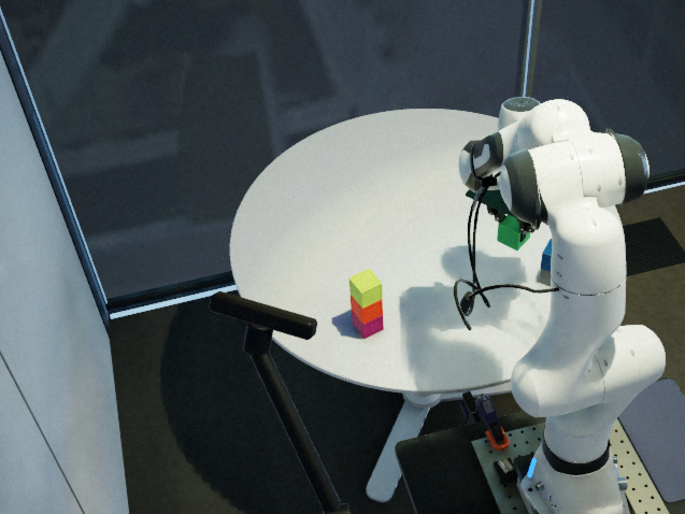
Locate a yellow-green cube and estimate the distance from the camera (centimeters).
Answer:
(369, 294), 206.7 centimeters

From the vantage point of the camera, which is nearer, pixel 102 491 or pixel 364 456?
pixel 102 491

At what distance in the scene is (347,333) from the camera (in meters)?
2.181

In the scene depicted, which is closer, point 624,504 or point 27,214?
point 624,504

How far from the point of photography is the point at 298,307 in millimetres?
2245

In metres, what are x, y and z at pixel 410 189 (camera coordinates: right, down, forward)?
(0.179, -0.177, 2.501)

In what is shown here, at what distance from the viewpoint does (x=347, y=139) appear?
265.7cm

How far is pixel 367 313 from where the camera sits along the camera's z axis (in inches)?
83.00

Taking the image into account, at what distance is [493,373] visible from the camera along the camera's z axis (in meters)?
2.082

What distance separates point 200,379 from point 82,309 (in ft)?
1.616

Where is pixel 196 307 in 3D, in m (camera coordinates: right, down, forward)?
(-0.496, 0.170, 3.216)

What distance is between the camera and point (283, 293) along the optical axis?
227.8 centimetres

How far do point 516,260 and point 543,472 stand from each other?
71.9cm

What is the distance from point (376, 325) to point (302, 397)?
2.805 ft

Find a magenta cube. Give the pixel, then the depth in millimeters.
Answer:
(371, 326), 2147 millimeters

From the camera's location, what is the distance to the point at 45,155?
2632mm

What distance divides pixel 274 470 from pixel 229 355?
1.504 ft

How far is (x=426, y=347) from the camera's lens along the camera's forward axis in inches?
84.30

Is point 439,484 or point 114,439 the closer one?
point 439,484
